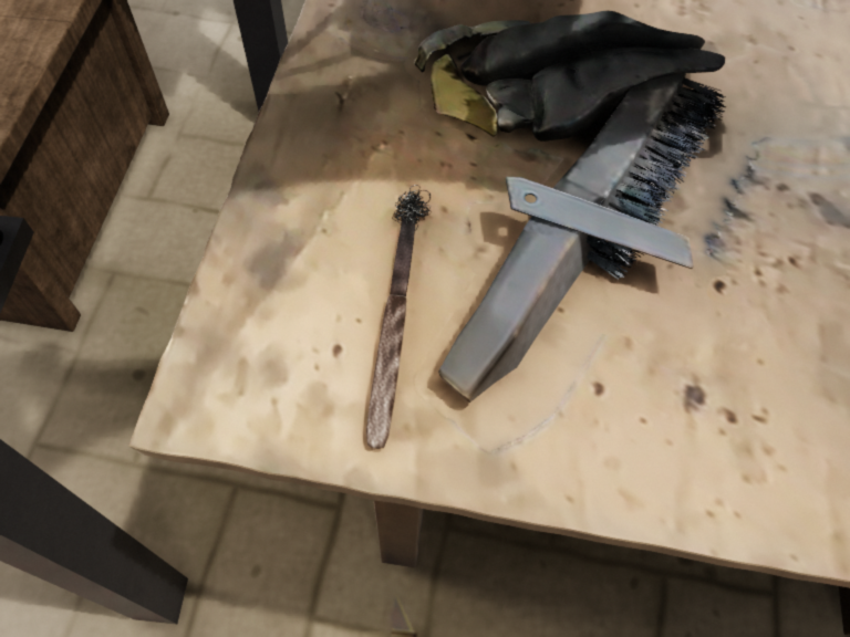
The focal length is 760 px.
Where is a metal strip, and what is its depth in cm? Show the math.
Location: (570, 212)
Edge pixels: (508, 190), (691, 251)
Size in the image = sqrt((691 - 508)**2 + (251 - 190)**2) = 193 px
Real size ~ 8.5 cm
Depth = focal length * real size / size in the image = 760 * 8.5 / 193 = 33.5 cm
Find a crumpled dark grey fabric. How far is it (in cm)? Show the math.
Location: (538, 86)
Edge pixels: (570, 14), (613, 108)
Size in the image = sqrt((613 - 570)**2 + (108 - 14)**2) = 103 px
Real size ~ 5.3 cm
Depth = focal length * real size / size in the image = 760 * 5.3 / 103 = 39.1 cm
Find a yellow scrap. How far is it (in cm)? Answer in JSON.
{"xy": [447, 81], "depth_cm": 41.4}
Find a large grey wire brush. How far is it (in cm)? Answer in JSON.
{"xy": [541, 256], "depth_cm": 33.2}
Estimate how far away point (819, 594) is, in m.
0.752
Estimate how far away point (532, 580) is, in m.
0.752
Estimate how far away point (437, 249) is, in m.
0.364
